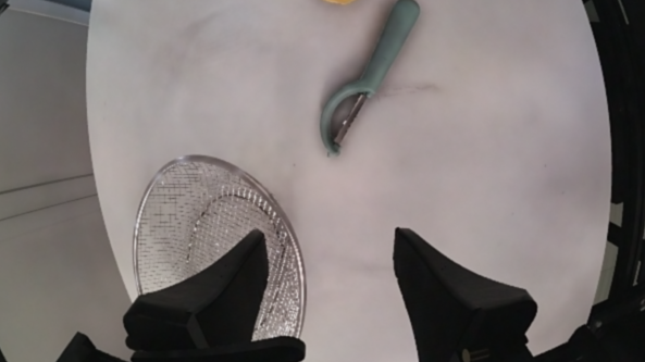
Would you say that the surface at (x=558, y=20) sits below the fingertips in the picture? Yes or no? No.
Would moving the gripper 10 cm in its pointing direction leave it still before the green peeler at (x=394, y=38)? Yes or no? Yes.
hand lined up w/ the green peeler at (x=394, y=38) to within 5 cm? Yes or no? No.
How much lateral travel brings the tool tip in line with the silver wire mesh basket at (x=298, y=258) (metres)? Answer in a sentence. The side offset from the fingertips to the silver wire mesh basket at (x=298, y=258) works out to 0.024 m left.
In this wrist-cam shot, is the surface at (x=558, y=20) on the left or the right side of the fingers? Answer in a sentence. The surface at (x=558, y=20) is positioned to the gripper's right.
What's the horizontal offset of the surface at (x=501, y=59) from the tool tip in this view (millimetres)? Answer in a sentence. With respect to the gripper tips, the lateral displacement of the surface at (x=501, y=59) is 162 mm right.
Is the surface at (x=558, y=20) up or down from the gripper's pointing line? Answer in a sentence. In the tool frame, the vertical direction toward the surface at (x=558, y=20) is up.
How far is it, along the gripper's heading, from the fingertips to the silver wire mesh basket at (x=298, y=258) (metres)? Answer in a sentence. The approach depth from the fingertips to the silver wire mesh basket at (x=298, y=258) is about 0.069 m.
